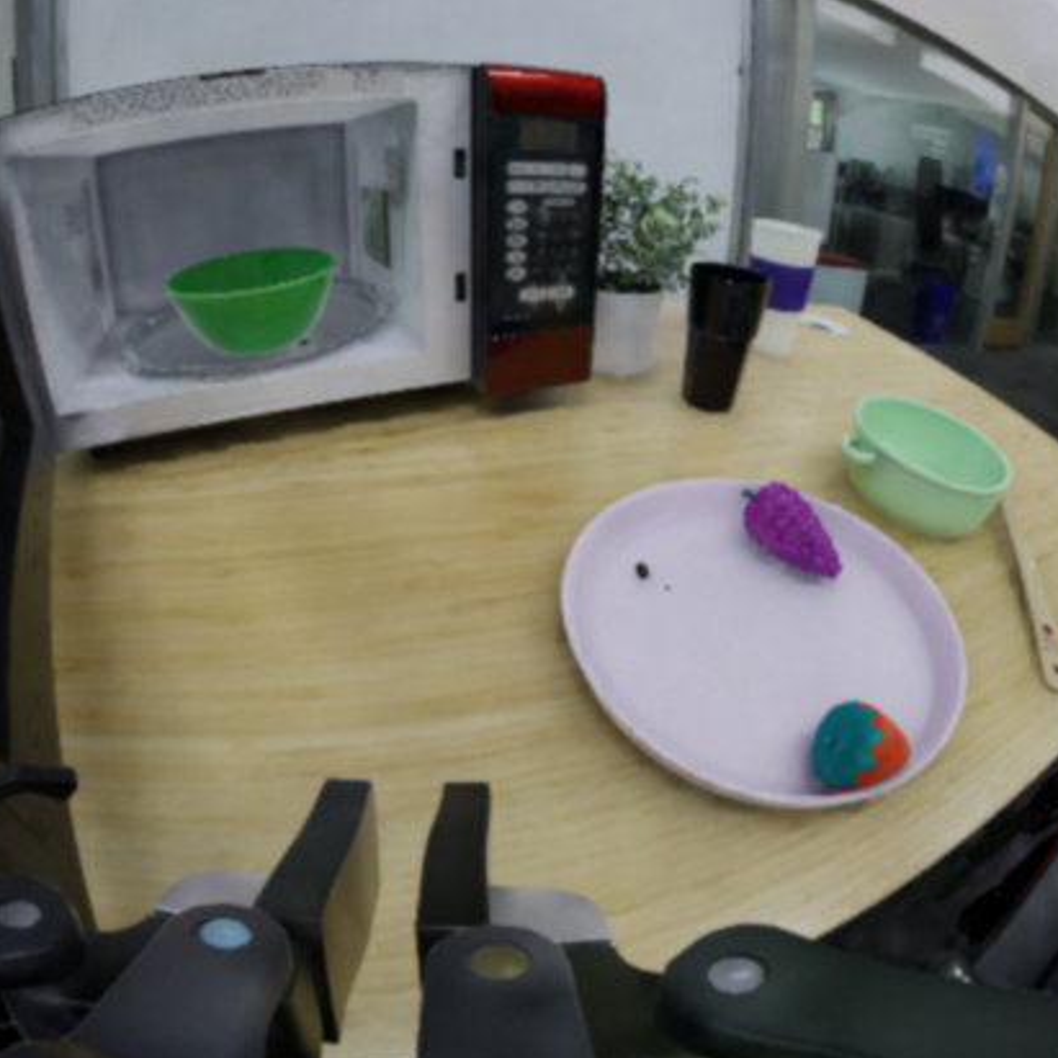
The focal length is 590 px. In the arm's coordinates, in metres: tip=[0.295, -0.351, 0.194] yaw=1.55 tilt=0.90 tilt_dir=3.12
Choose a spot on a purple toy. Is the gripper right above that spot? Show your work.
Purple toy: pixel (778, 529)
Going straight down, the gripper lands at: (441, 968)
Offset right in the picture ≈ 0.199 m
Offset up in the picture ≈ 0.220 m
Picture right, in the arm's axes = (cos(yaw), sin(yaw)) = (cos(1.55), sin(1.55)) = (0.021, 1.000)
Picture up, in the arm's axes = (-sin(yaw), cos(yaw)) = (-1.000, 0.021)
Move = offset right × picture right + offset up × picture up = 0.199 × (0.021, 1.000) + 0.220 × (-1.000, 0.021) = (-0.216, 0.204) m
Goal = tip + move = (0.295, -0.351) + (-0.216, 0.204) = (0.079, -0.147) m
Length of the move = √((-0.216)² + 0.204²) = 0.297 m
Lined up (within 0.02 m)? 0.297 ≥ 0.02, so no
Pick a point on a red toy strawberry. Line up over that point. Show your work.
Red toy strawberry: pixel (848, 747)
Going straight down, the gripper lands at: (441, 968)
Offset right in the picture ≈ 0.171 m
Offset up in the picture ≈ 0.065 m
Picture right, in the arm's axes = (cos(yaw), sin(yaw)) = (cos(1.55), sin(1.55)) = (0.021, 1.000)
Picture up, in the arm's axes = (-sin(yaw), cos(yaw)) = (-1.000, 0.021)
Move = offset right × picture right + offset up × picture up = 0.171 × (0.021, 1.000) + 0.065 × (-1.000, 0.021) = (-0.061, 0.172) m
Goal = tip + move = (0.295, -0.351) + (-0.061, 0.172) = (0.234, -0.179) m
Length of the move = √((-0.061)² + 0.172²) = 0.182 m
Lined up to begin with (within 0.02 m)? 0.182 ≥ 0.02, so no
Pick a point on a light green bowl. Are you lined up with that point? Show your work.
Light green bowl: pixel (928, 487)
Going straight down, the gripper lands at: (441, 968)
Offset right in the picture ≈ 0.342 m
Offset up in the picture ≈ 0.241 m
Picture right, in the arm's axes = (cos(yaw), sin(yaw)) = (cos(1.55), sin(1.55)) = (0.021, 1.000)
Picture up, in the arm's axes = (-sin(yaw), cos(yaw)) = (-1.000, 0.021)
Move = offset right × picture right + offset up × picture up = 0.342 × (0.021, 1.000) + 0.241 × (-1.000, 0.021) = (-0.234, 0.347) m
Goal = tip + move = (0.295, -0.351) + (-0.234, 0.347) = (0.061, -0.004) m
Length of the move = √((-0.234)² + 0.347²) = 0.419 m
Lined up (within 0.02 m)? 0.419 ≥ 0.02, so no
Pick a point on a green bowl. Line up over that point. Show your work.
Green bowl: pixel (261, 302)
Going straight down, the gripper lands at: (441, 968)
Offset right in the picture ≈ -0.155 m
Offset up in the picture ≈ 0.394 m
Picture right, in the arm's axes = (cos(yaw), sin(yaw)) = (cos(1.55), sin(1.55)) = (0.021, 1.000)
Picture up, in the arm's axes = (-sin(yaw), cos(yaw)) = (-1.000, 0.021)
Move = offset right × picture right + offset up × picture up = -0.155 × (0.021, 1.000) + 0.394 × (-1.000, 0.021) = (-0.397, -0.147) m
Goal = tip + move = (0.295, -0.351) + (-0.397, -0.147) = (-0.102, -0.498) m
Length of the move = √((-0.397)² + (-0.147)²) = 0.423 m
Lined up to begin with (within 0.02 m)? 0.423 ≥ 0.02, so no
